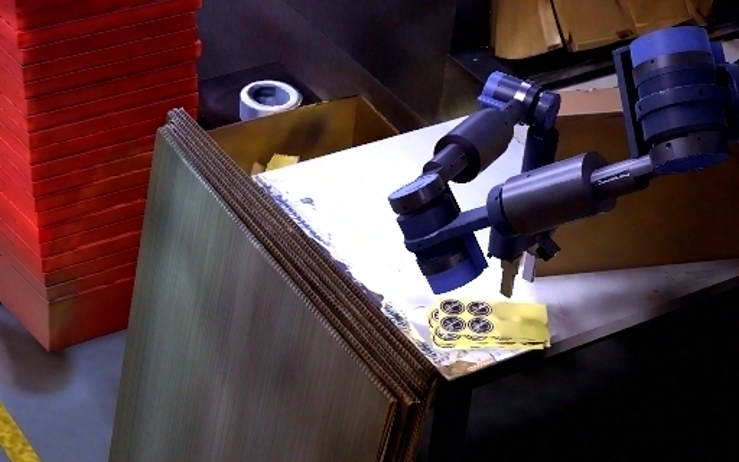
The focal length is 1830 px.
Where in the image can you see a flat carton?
(302, 243)

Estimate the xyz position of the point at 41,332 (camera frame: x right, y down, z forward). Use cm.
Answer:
(-68.8, 21.3, 384.0)

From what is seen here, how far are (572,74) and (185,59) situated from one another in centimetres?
76.6

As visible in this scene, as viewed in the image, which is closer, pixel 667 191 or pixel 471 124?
pixel 471 124

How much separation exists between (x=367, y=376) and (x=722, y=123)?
78.0 centimetres

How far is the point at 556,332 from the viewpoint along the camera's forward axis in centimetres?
283.6

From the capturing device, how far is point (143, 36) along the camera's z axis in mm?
3550

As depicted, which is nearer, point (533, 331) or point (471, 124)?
point (471, 124)

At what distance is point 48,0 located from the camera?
3.381 meters

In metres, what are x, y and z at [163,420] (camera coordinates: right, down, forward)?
(-0.374, 0.345, 3.330)

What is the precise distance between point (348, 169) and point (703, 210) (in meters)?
0.616

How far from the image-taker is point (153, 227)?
10.710 feet

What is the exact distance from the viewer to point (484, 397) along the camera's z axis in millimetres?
3839

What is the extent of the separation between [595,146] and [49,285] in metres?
1.382

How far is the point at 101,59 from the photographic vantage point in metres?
3.525

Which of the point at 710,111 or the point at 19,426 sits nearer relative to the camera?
the point at 710,111

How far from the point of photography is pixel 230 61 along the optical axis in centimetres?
428.7

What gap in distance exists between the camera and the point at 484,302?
2.871 meters

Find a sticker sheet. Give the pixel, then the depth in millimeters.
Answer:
(448, 337), 2797 millimeters
